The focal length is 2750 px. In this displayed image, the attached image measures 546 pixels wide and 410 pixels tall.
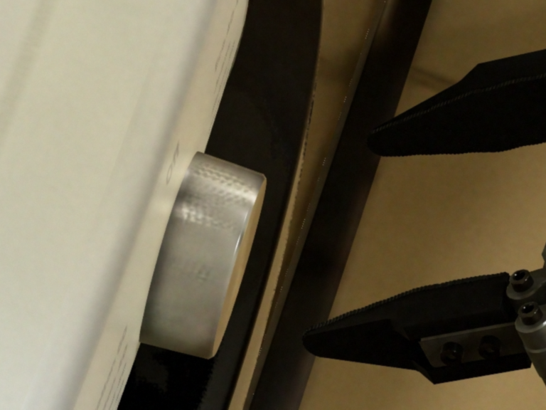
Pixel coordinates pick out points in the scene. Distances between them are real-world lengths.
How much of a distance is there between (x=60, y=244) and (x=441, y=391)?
903 mm

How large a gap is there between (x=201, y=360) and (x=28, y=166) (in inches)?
6.60

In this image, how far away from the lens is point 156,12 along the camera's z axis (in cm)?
69.4

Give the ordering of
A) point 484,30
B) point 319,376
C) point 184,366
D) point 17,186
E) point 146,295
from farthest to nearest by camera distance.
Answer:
point 484,30, point 319,376, point 184,366, point 146,295, point 17,186

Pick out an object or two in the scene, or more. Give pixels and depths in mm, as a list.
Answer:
- silver control knob (207, 207): 721 mm

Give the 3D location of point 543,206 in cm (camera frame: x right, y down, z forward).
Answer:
(15.8, 0.1, 161.0)

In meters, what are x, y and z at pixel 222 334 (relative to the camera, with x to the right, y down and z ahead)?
(-0.014, 0.035, 0.753)

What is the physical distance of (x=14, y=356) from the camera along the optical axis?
649 millimetres

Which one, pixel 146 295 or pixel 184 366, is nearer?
pixel 146 295

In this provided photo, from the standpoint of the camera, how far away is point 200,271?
0.72 meters

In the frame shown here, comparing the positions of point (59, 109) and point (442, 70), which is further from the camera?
point (442, 70)

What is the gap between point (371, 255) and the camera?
1.57m

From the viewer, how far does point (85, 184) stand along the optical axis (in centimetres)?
67.1

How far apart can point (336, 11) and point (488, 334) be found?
101.6 centimetres

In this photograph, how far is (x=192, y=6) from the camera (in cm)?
69.9

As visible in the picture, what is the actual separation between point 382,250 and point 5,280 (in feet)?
3.04

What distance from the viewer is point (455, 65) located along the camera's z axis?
1.63 meters

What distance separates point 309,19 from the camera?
36.78 inches
